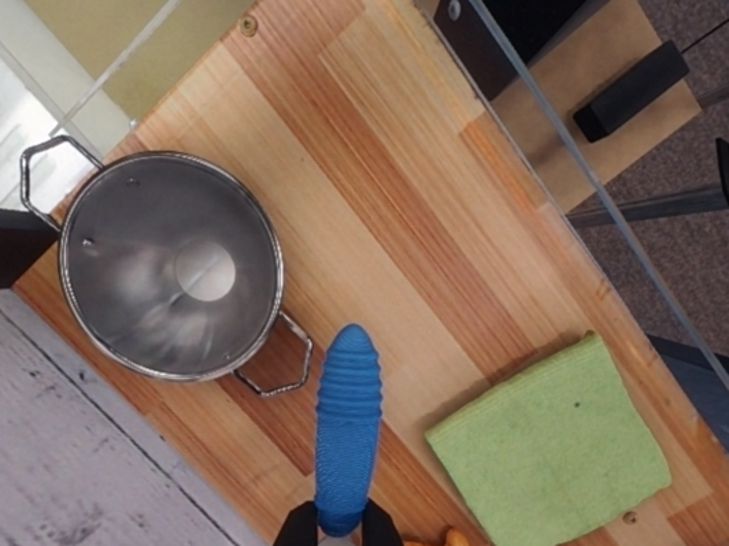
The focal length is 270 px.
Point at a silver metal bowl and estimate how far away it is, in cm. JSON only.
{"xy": [144, 270], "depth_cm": 13.7}
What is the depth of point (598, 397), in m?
0.135
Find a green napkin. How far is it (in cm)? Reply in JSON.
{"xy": [555, 468], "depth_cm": 14.4}
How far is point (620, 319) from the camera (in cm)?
13.9
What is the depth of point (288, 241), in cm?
13.7
